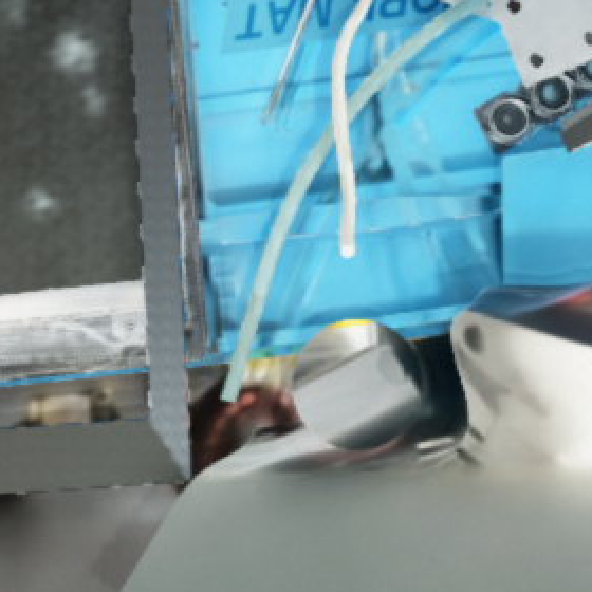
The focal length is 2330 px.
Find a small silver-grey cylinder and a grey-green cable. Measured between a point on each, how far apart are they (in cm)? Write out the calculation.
Small silver-grey cylinder: at (371, 404), depth: about 74.7 cm
Grey-green cable: at (256, 299), depth: about 75.3 cm
Difference across the image: about 5.0 cm
Depth difference = 75.3 - 74.7 = 0.6 cm
Total distance = sqrt(difference across the image^2 + depth difference^2) = sqrt(5.0^2 + 0.6^2) = 5.0 cm
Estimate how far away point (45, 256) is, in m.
0.760
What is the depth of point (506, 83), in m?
0.785
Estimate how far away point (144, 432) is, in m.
0.752
